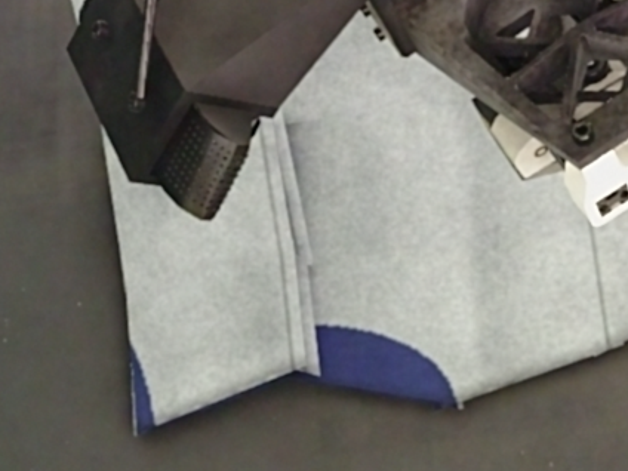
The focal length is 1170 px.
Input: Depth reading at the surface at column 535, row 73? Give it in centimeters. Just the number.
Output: 31.2
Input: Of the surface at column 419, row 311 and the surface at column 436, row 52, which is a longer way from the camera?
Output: surface at column 419, row 311
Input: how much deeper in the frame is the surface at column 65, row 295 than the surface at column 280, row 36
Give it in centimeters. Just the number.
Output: 27.6
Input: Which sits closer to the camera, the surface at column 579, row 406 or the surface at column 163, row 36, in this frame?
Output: surface at column 163, row 36
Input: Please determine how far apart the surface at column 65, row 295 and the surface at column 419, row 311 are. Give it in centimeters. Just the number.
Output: 17.5
